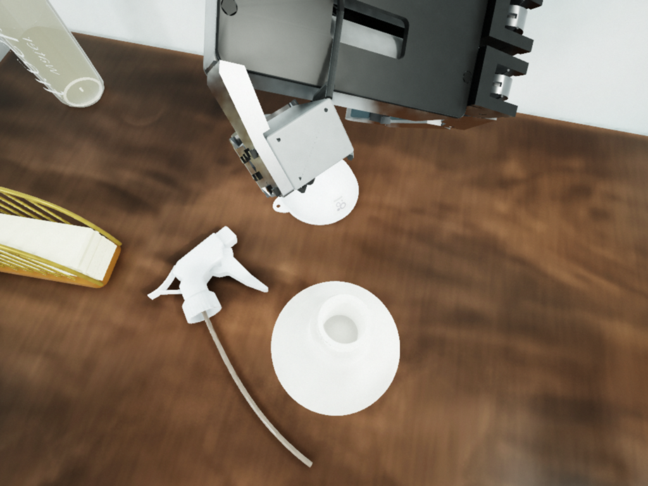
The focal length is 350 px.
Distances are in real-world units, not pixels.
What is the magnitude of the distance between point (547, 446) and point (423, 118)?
286mm

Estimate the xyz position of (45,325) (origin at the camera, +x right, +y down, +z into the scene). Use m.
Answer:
(-0.254, 0.075, 0.319)

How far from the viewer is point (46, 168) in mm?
382

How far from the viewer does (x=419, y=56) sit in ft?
0.51

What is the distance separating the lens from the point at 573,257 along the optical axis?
350mm

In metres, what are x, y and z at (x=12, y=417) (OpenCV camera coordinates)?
(-0.259, 0.145, 0.290)

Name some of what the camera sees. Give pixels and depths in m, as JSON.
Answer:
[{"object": "gold wire napkin holder", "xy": [16, 269], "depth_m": 0.324}, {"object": "translucent bottle", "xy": [52, 49], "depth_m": 0.346}, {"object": "napkins", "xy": [87, 260], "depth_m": 0.300}]

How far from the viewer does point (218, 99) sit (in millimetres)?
135

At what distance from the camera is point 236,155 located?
39.2cm

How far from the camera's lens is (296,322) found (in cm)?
21.8

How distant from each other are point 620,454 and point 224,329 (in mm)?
348

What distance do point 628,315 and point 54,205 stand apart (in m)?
0.51

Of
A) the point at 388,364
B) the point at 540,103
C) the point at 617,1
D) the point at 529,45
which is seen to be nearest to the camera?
the point at 529,45

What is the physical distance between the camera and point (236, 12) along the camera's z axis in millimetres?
120

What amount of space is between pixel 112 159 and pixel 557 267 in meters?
0.48

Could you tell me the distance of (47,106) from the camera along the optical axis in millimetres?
415

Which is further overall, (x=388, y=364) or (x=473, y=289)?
(x=473, y=289)

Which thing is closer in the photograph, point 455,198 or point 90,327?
point 90,327
